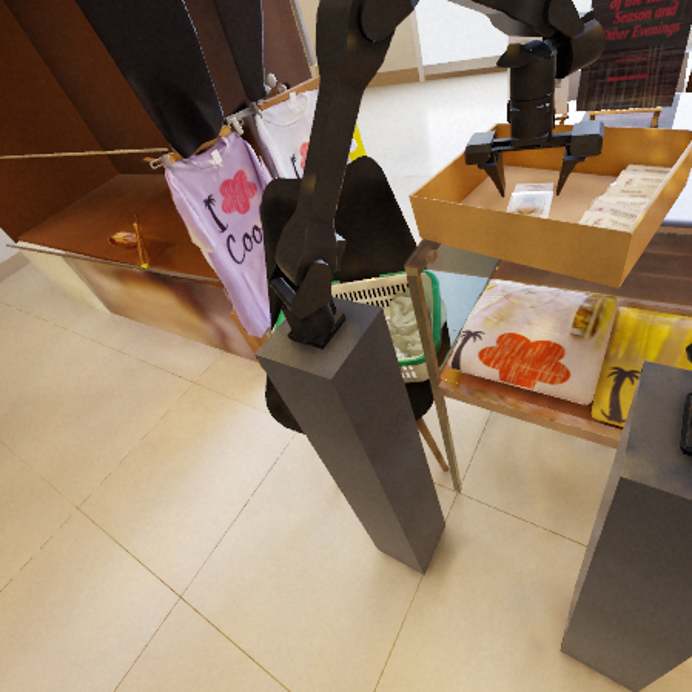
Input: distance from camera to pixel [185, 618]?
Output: ~1.21 m
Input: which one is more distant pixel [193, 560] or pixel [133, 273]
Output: pixel [133, 273]
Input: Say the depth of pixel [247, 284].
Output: ~1.47 m
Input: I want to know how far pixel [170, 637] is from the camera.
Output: ~1.18 m
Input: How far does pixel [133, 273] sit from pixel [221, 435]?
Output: ~0.84 m
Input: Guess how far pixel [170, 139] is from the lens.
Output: ~1.12 m
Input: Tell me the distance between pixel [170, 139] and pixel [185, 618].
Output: ~1.30 m
